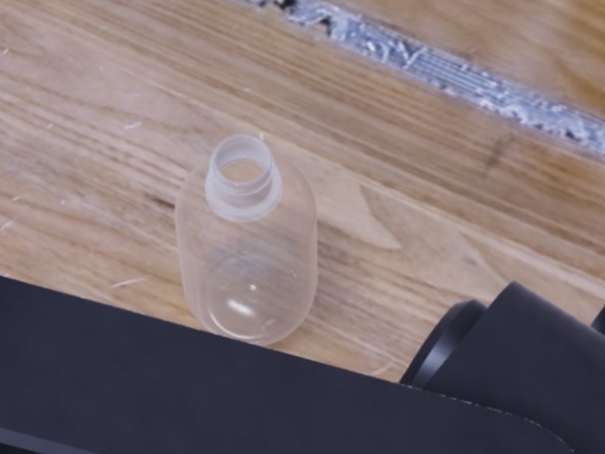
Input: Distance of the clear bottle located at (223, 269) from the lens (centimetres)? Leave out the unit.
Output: 69.8
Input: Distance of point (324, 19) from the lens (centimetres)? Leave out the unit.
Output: 86.7
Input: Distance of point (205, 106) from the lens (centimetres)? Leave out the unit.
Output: 84.3
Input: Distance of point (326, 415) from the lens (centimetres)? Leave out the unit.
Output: 34.3
